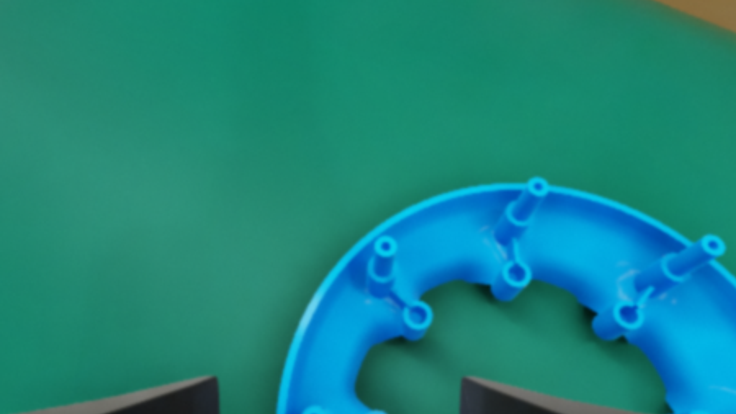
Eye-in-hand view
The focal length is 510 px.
Is distance camera to the blue plastic ring at pixel (365, 300) smaller than 30 centimetres? Answer yes or no.
yes
From the camera, how far is the surface at (568, 193)?
about 12.8 centimetres
how far the surface at (90, 403) from the blue plastic ring at pixel (365, 300)
about 7.2 centimetres
Find the depth of the surface at (345, 352).
about 12.4 centimetres
Report the depth value at the surface at (298, 393).
about 11.2 centimetres
